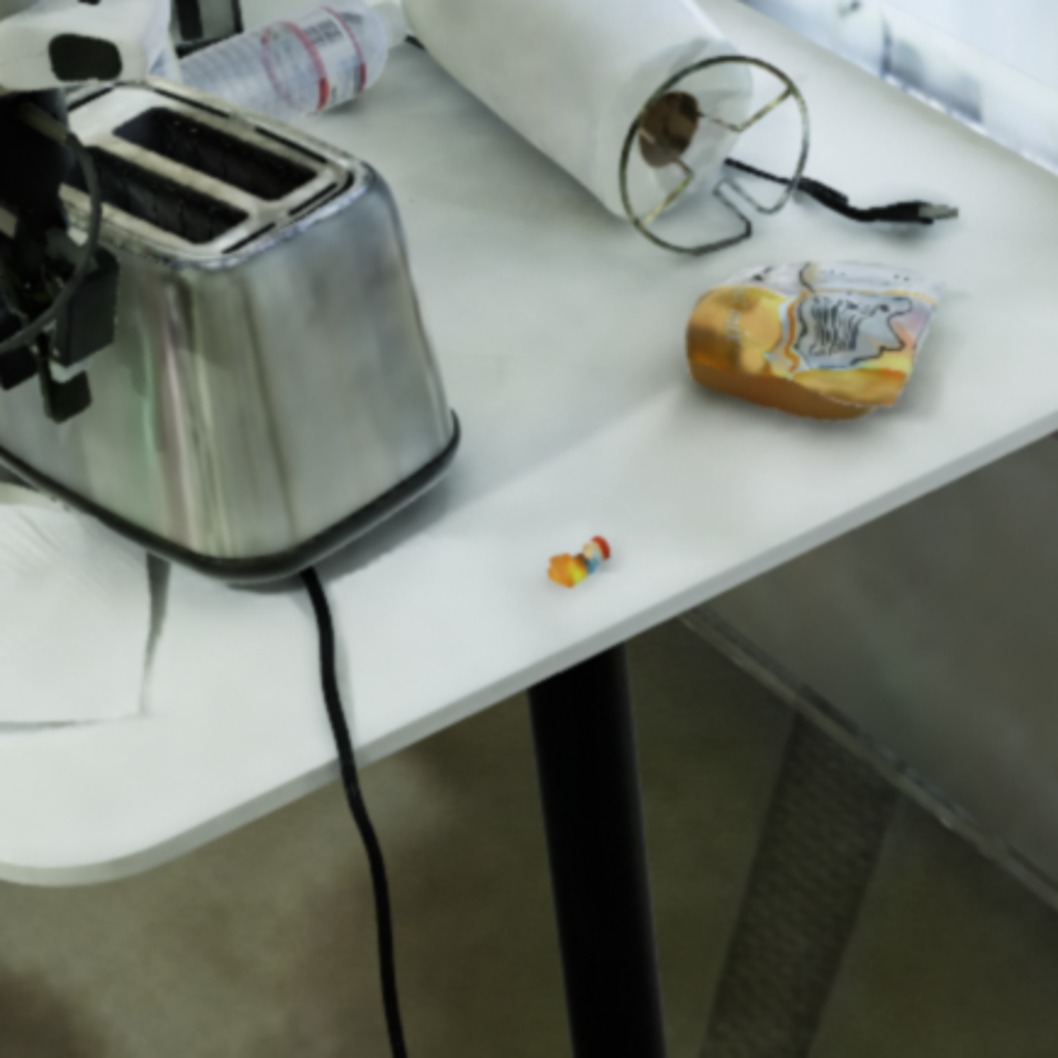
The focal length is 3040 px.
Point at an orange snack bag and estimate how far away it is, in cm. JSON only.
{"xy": [791, 330], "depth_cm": 167.0}
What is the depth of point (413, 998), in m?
2.354
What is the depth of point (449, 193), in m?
1.894
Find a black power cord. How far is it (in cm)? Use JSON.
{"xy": [388, 993], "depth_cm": 146.7}
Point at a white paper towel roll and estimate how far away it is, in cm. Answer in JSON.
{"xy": [491, 18], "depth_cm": 191.7}
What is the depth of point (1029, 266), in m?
1.764
